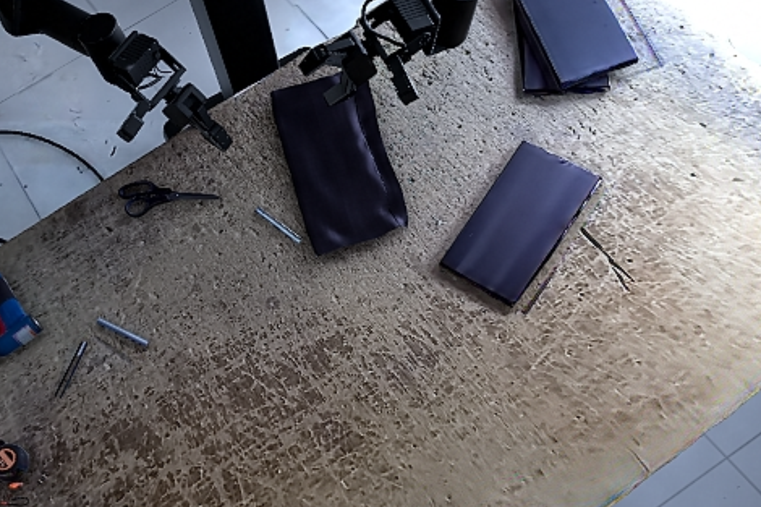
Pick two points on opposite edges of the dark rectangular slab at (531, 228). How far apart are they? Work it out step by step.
Actual size: about 17.1 cm
Edges: (484, 196), (558, 247)
Apparent size = sqrt((558 - 484)^2 + (247 - 196)^2) = 90 px
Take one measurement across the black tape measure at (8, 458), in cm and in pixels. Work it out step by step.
Actual size: about 7.3 cm
Edges: (0, 482), (14, 444)
Apparent size = sqrt((14 - 0)^2 + (482 - 444)^2) = 40 px
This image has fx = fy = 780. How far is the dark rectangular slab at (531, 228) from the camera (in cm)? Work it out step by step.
Distance = focal length * actual size / apparent size = 780 * 17.1 / 90 = 148.2 cm
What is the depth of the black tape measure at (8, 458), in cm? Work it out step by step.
Distance = focal length * actual size / apparent size = 780 * 7.3 / 40 = 142.3 cm
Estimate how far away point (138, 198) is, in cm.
164.6
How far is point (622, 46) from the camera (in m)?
1.576
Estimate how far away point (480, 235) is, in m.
1.486
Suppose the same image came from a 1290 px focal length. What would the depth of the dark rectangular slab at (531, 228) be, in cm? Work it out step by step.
Distance = focal length * actual size / apparent size = 1290 * 17.1 / 90 = 245.1 cm
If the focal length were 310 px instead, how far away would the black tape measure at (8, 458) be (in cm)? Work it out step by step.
Distance = focal length * actual size / apparent size = 310 * 7.3 / 40 = 56.6 cm
